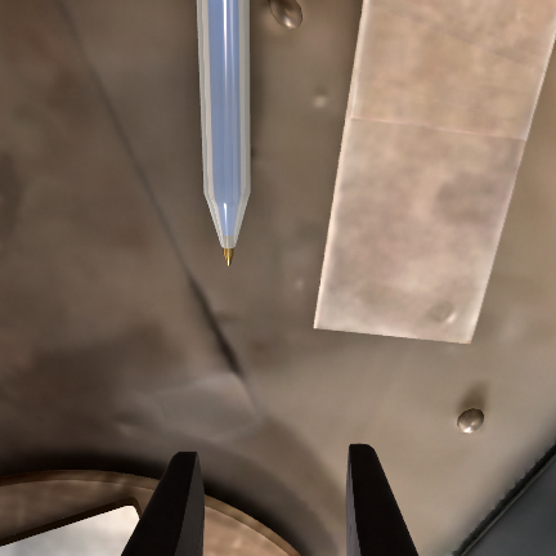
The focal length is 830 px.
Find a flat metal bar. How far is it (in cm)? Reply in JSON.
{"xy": [409, 116], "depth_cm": 17.2}
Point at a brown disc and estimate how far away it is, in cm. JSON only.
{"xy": [77, 493], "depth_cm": 21.1}
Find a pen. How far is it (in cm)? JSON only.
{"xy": [216, 101], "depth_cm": 16.3}
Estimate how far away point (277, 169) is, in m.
0.181
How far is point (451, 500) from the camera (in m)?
0.229
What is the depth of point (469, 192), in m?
0.180
